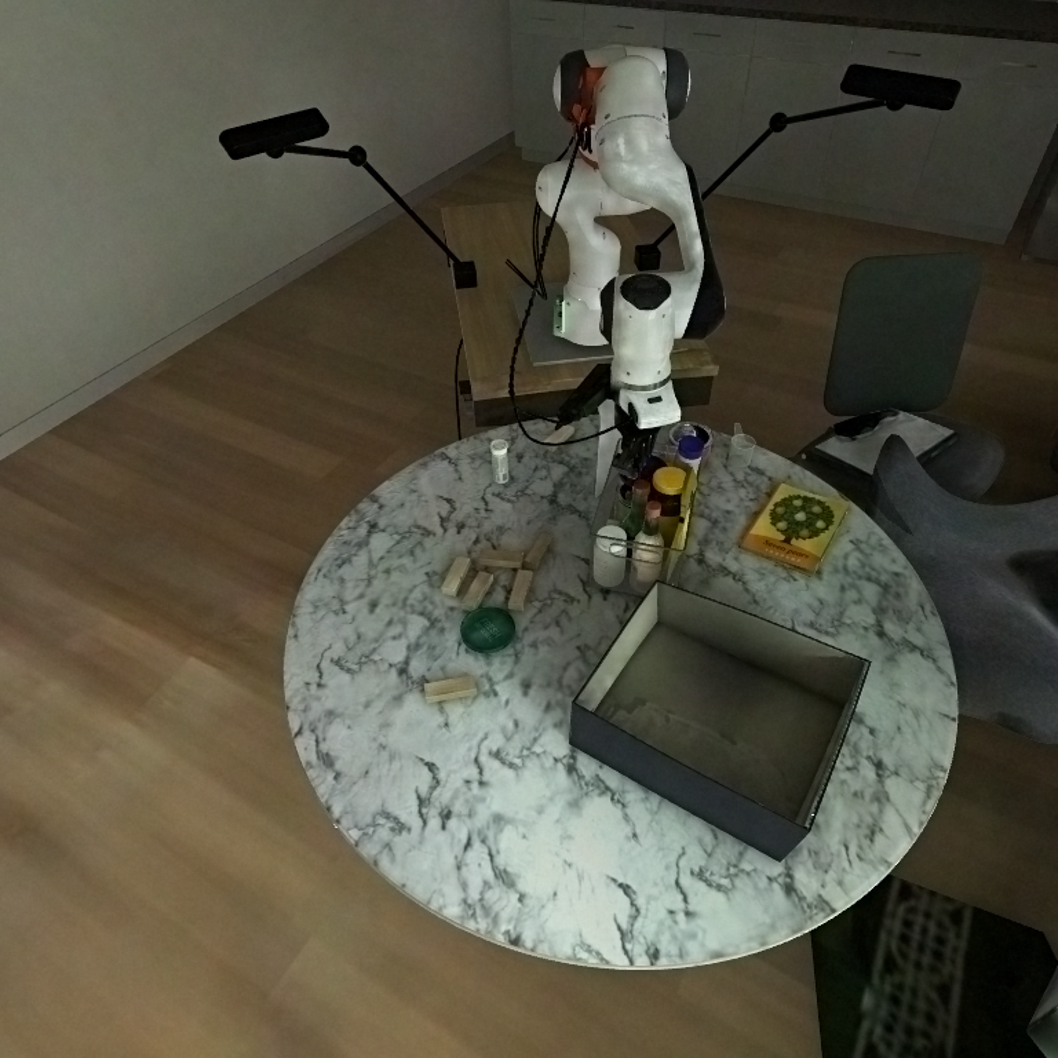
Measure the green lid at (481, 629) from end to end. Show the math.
Physical size ≈ 8.8 cm
Endpoints: (460, 629), (514, 629)
Size in the image = 514 - 460 = 54 px
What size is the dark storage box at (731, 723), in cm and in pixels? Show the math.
Physical size ≈ 32.0 cm
Endpoints: (595, 669), (834, 765)
Size in the image = √((834 - 595)² + (765 - 669)²) = 258 px
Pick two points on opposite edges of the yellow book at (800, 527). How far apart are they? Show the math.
Physical size ≈ 13.4 cm
Endpoints: (760, 511), (831, 540)
Size in the image = √((831 - 760)² + (540 - 511)²) = 77 px
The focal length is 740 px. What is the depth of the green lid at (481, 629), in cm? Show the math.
Distance = focal length × physical size / size in the image = 740 × 8.8 / 54 = 120.6 cm
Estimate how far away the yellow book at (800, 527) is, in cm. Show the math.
Distance = focal length × physical size / size in the image = 740 × 13.4 / 77 = 128.8 cm
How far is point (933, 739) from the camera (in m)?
1.035
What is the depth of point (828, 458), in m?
1.906
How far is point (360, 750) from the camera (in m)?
1.048
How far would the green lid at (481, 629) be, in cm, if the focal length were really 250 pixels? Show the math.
Distance = focal length × physical size / size in the image = 250 × 8.8 / 54 = 40.7 cm
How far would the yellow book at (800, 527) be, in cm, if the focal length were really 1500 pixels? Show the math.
Distance = focal length × physical size / size in the image = 1500 × 13.4 / 77 = 261.0 cm
